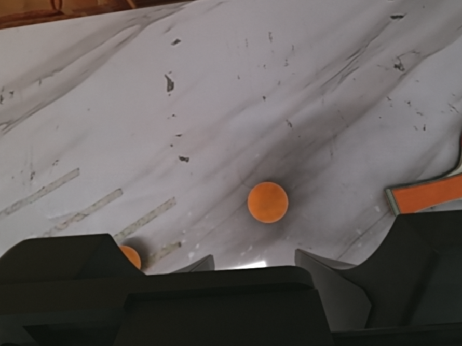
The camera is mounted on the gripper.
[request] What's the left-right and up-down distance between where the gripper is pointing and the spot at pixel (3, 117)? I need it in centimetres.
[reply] 29.1 centimetres left, then 3.7 centimetres up
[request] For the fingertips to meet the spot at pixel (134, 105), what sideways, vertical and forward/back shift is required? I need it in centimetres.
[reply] 13.4 centimetres left, then 5.0 centimetres up, then 18.0 centimetres forward
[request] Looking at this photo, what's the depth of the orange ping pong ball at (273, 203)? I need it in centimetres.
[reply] ~21.9 centimetres
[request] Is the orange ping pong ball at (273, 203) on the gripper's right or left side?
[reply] right
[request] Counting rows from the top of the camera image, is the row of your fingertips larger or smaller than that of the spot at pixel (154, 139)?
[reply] larger
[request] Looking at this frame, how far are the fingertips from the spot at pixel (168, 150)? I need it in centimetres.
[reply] ~16.8 centimetres
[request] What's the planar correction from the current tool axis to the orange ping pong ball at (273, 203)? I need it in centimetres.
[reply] 2.1 centimetres right, then 1.1 centimetres down
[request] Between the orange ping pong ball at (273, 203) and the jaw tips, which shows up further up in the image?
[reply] the orange ping pong ball at (273, 203)
